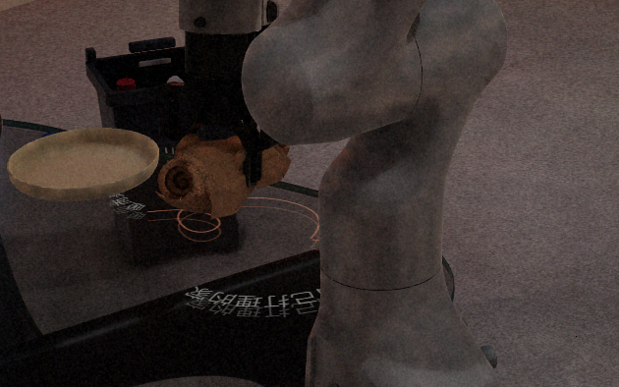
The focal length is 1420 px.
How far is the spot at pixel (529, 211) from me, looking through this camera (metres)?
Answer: 2.59 meters
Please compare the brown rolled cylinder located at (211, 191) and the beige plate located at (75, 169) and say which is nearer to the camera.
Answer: the brown rolled cylinder
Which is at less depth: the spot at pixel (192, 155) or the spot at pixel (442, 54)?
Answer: the spot at pixel (442, 54)
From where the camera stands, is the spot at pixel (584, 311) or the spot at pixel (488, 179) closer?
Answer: the spot at pixel (584, 311)
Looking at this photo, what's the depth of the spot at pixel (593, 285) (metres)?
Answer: 2.32 meters
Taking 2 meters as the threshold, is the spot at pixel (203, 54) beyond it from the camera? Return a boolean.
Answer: false
